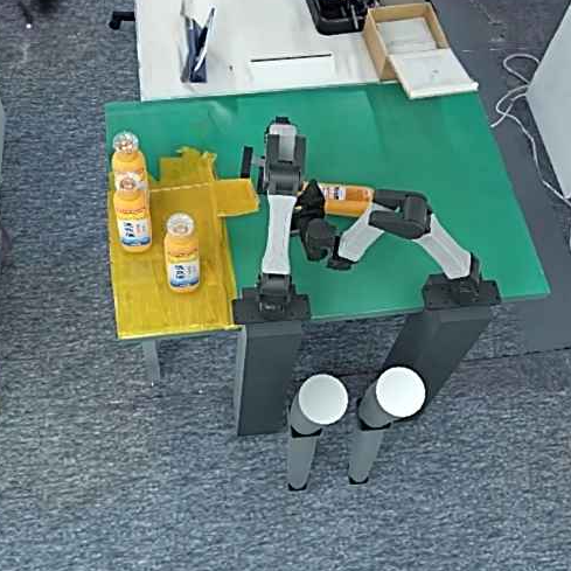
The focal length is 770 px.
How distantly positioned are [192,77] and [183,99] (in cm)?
8.3

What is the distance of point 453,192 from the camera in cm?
228.8

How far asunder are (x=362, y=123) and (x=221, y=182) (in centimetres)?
49.6

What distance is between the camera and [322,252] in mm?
1925

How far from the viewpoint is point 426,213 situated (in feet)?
5.797

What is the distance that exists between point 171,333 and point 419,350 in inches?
27.60

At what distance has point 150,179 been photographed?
2218mm

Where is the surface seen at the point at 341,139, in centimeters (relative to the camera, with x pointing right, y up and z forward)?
(17.1, 44.6, 234.7)

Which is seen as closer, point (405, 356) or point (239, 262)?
point (239, 262)

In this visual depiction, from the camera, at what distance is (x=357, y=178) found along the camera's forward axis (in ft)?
7.491

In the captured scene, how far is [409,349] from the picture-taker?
227.0 cm

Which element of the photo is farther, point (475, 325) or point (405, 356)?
point (405, 356)

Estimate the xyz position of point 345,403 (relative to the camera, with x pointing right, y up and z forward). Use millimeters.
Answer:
(150, -298, 1940)

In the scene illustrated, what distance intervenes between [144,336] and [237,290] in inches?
11.06

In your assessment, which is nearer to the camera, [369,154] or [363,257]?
[363,257]

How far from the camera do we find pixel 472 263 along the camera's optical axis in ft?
6.221

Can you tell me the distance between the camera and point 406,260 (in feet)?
7.089
